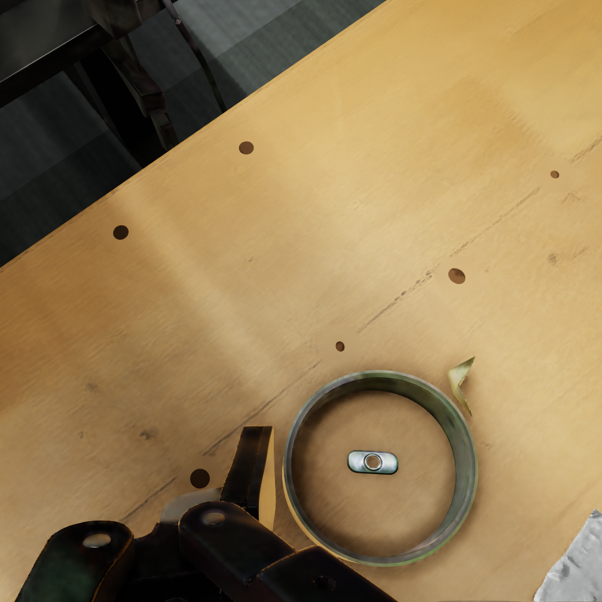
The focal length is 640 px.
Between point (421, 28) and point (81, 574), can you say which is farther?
point (421, 28)

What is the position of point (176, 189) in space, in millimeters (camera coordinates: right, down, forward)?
(-66, -60, 339)

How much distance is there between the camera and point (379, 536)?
285 millimetres

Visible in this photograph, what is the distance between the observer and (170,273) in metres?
0.325

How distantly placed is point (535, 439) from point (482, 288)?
76 millimetres

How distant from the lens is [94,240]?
0.332 meters

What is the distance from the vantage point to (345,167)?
34.0 centimetres

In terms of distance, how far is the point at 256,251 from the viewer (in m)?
0.327

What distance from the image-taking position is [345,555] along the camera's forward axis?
26.1 cm

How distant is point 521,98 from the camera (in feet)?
1.149

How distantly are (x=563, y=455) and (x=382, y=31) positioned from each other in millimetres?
248

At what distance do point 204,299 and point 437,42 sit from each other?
0.198 metres

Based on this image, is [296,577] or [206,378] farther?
[206,378]

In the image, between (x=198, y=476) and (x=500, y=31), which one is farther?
(x=500, y=31)

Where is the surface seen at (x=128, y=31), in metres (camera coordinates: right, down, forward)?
(-0.101, -0.158, 0.373)

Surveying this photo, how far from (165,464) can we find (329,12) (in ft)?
4.401

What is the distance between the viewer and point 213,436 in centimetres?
30.0
